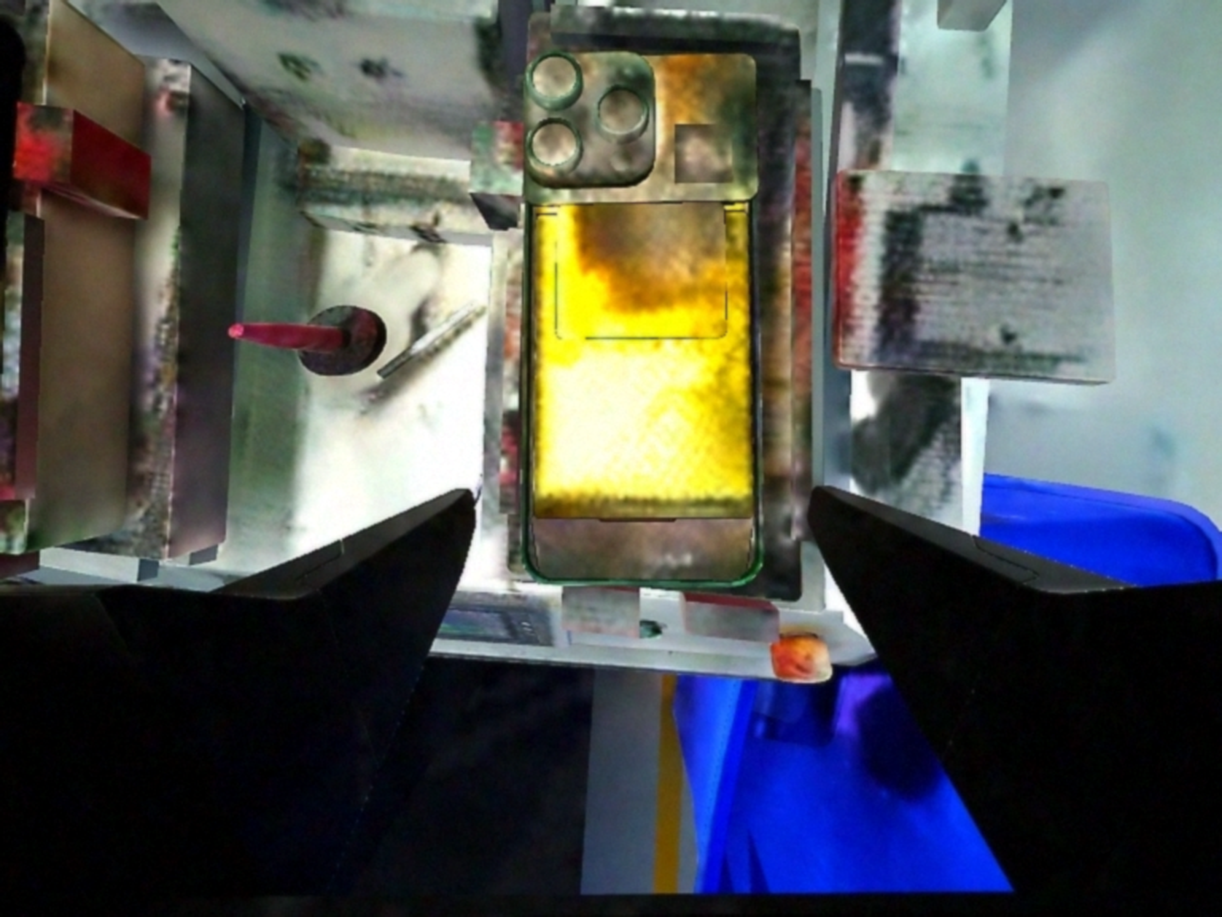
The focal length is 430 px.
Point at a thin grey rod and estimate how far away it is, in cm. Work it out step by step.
Pixel: (420, 341)
Opposite edges: (380, 375), (477, 302)
Size in the image = sqrt((477 - 380)**2 + (375 - 302)**2) = 121 px
Real size ~ 5.7 cm
Distance from the camera = focal length * real size / size in the image = 430 * 5.7 / 121 = 20.3 cm
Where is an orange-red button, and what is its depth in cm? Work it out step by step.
Pixel: (799, 664)
Opposite edges: (801, 636), (801, 682)
Size in the image = 682 - 636 = 46 px
Real size ~ 2.6 cm
Distance from the camera = focal length * real size / size in the image = 430 * 2.6 / 46 = 24.3 cm
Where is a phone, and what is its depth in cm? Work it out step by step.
Pixel: (667, 253)
Opposite edges: (642, 56), (642, 585)
Size in the image = 585 - 56 = 529 px
Real size ~ 15.3 cm
Distance from the camera = focal length * real size / size in the image = 430 * 15.3 / 529 = 12.4 cm
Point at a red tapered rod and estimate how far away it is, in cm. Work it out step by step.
Pixel: (341, 347)
Opposite edges: (250, 340), (386, 340)
Size in the image = 386 - 250 = 136 px
Real size ~ 6.0 cm
Distance from the camera = focal length * real size / size in the image = 430 * 6.0 / 136 = 19.0 cm
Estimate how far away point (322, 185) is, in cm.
19.9
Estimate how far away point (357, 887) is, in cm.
25.7
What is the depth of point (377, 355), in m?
0.209
